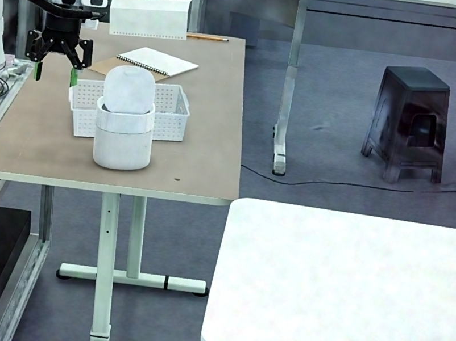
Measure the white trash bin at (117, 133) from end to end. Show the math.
True size: about 24.1 cm
Edges: (120, 169), (129, 65)
Apparent size = sqrt((129 - 120)^2 + (169 - 65)^2) = 104 px
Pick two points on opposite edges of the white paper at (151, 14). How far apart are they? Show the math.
True size: about 20.9 cm
Edges: (110, 11), (187, 17)
Apparent size = sqrt((187 - 110)^2 + (17 - 11)^2) = 77 px
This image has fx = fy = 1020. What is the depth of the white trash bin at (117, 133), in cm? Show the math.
Distance from the camera = focal length * true size / apparent size = 1020 * 24.1 / 104 = 236.4 cm
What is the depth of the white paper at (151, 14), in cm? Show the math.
Distance from the camera = focal length * true size / apparent size = 1020 * 20.9 / 77 = 276.9 cm
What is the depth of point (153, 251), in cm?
382.2
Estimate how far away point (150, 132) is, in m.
2.327
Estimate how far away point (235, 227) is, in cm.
212.6
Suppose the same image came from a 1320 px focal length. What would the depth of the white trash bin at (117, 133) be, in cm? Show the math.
Distance from the camera = focal length * true size / apparent size = 1320 * 24.1 / 104 = 305.9 cm
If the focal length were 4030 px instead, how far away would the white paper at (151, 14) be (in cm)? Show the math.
Distance from the camera = focal length * true size / apparent size = 4030 * 20.9 / 77 = 1093.9 cm
